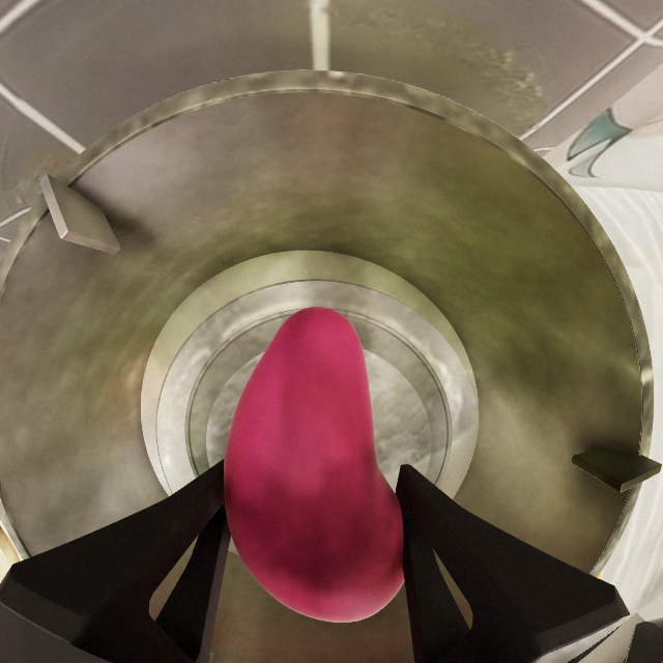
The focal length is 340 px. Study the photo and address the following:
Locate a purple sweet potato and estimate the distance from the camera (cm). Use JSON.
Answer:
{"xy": [328, 568], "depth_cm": 7.0}

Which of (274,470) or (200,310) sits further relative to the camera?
(200,310)

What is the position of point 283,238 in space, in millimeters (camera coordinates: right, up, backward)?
(-20, 38, -138)

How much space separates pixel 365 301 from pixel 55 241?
121 mm

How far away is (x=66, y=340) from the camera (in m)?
0.101

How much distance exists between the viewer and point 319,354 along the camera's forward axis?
0.082 meters

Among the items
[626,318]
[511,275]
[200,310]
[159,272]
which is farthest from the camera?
[200,310]

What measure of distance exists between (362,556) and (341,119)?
0.366 feet

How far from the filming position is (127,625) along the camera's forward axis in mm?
34

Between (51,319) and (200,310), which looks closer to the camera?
(51,319)

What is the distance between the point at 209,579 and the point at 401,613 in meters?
0.104

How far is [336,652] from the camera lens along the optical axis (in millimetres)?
108

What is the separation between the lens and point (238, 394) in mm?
148

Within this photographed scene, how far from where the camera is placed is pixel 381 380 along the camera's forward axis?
0.149 m

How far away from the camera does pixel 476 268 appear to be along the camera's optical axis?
0.373ft

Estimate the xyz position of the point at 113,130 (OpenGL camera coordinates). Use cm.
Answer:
(-5.7, 5.2, -6.6)

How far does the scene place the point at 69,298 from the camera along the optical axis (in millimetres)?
94

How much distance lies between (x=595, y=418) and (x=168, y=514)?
12.8cm
